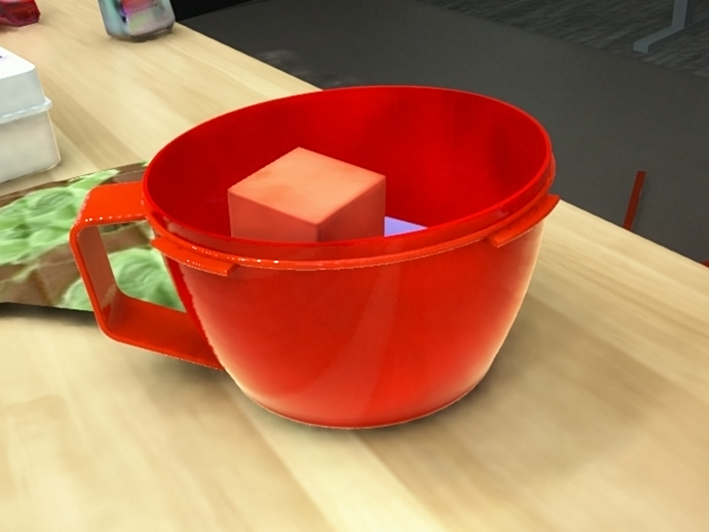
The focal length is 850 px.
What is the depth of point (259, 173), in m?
0.273
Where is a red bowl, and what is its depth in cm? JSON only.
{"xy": [307, 319], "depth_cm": 24.6}
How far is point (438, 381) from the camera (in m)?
0.272
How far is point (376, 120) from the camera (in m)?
0.348
